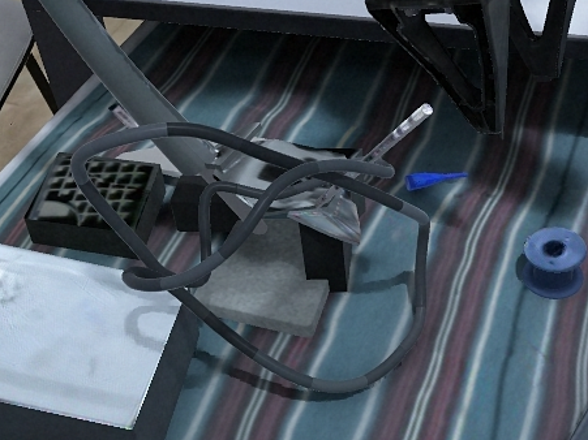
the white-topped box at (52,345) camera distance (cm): 43.4
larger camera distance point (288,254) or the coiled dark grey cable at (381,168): point (288,254)
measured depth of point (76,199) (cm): 52.5
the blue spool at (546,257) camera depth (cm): 46.1
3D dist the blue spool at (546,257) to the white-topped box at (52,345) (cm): 22.3
